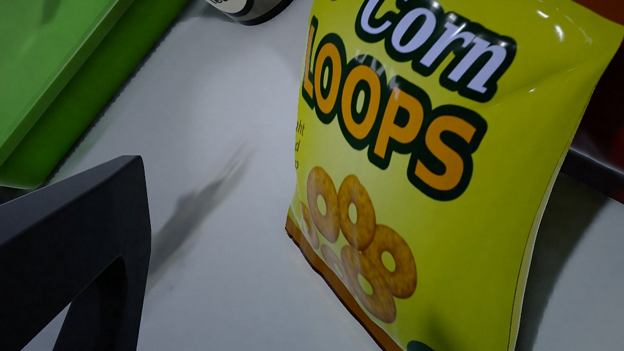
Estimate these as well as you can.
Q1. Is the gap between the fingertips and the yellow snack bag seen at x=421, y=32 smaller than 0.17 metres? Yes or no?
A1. yes

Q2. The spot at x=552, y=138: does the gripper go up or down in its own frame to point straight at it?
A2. down

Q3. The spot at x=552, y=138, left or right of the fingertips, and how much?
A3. 1.8 inches right

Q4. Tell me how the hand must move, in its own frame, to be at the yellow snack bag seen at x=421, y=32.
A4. 0.7 inches right, 1.0 inches down, 4.7 inches forward

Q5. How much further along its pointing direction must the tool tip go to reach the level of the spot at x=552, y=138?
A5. approximately 3.2 inches

